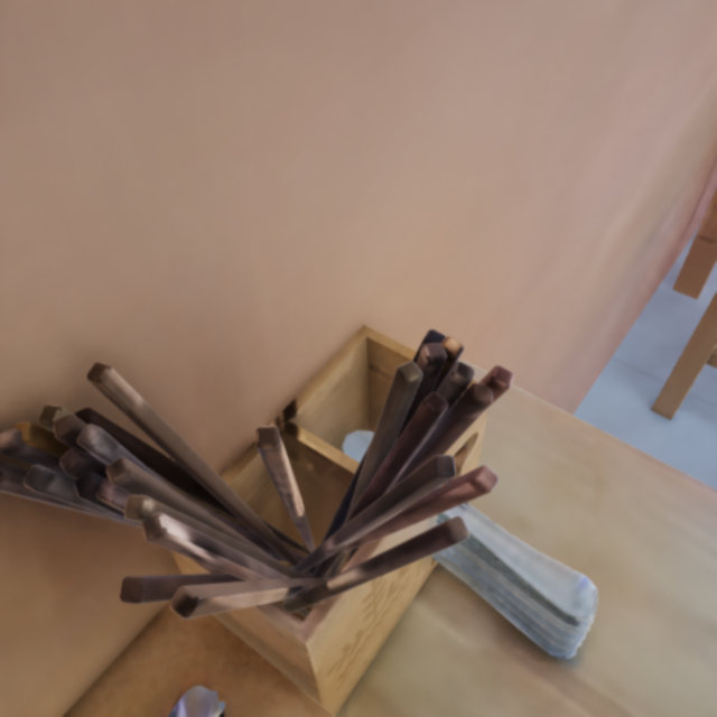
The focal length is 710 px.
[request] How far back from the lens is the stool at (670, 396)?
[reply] I'd estimate 1410 mm.
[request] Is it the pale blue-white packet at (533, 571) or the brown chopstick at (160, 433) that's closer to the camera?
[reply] It's the brown chopstick.
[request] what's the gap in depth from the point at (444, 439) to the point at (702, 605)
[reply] My estimate is 201 mm.
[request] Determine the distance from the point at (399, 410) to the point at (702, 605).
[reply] Best guess: 330 mm.
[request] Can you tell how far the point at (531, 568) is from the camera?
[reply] I'd estimate 389 mm.
